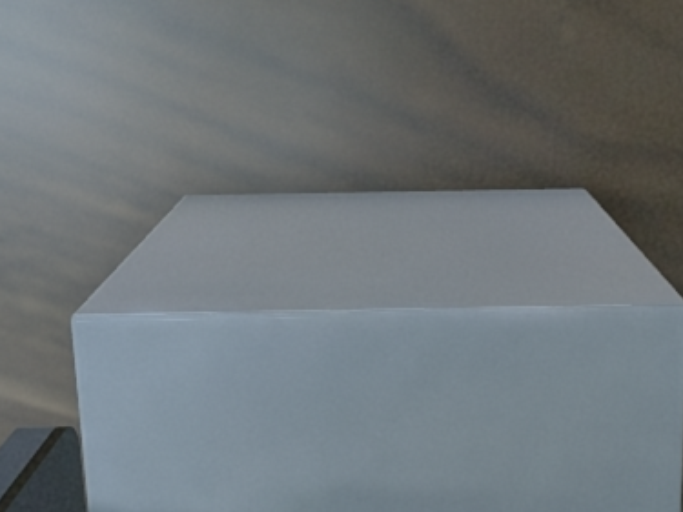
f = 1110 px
The actual distance between the spot at pixel (121, 99) and the spot at pixel (576, 316) is close to 0.093 m.
The spot at pixel (534, 460) has a depth from the camera of 0.119 m.
The camera sees the spot at pixel (576, 316) at a depth of 0.115 m.
In camera coordinates, the spot at pixel (121, 99) has a depth of 0.178 m.
The camera sees the spot at pixel (439, 141) at a depth of 0.178 m.
